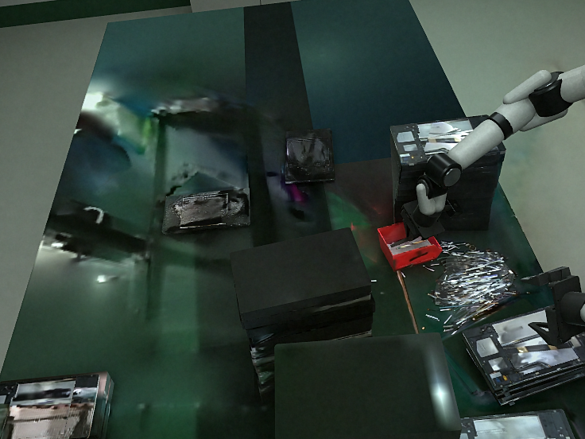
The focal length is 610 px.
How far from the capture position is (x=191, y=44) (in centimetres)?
251.4

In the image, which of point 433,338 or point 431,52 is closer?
point 433,338

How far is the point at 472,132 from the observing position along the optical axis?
136.3 centimetres

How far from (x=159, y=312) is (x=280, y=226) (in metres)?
0.412

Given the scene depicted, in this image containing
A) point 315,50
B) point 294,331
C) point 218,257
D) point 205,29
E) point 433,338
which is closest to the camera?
point 433,338

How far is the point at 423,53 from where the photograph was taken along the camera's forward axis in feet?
7.561

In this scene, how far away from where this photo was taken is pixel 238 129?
2.070 m

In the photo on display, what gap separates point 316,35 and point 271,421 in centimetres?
165.5

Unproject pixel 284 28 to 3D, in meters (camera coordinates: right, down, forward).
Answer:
(-0.031, -0.791, 2.541)

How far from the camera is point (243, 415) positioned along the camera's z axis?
132.8cm

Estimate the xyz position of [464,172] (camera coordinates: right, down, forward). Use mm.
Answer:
(417, -115, 1489)

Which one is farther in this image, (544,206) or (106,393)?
(544,206)

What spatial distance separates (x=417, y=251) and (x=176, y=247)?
65.7cm

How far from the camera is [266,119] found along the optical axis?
82.50 inches

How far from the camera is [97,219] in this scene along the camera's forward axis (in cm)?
181.5

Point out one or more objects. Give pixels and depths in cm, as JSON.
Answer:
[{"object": "flat rectangular box", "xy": [71, 411], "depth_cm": 130.4}, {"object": "red bin", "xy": [396, 235], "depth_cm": 162.1}]

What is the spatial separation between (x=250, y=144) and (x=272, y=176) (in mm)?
182

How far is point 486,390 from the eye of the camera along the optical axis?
1319mm
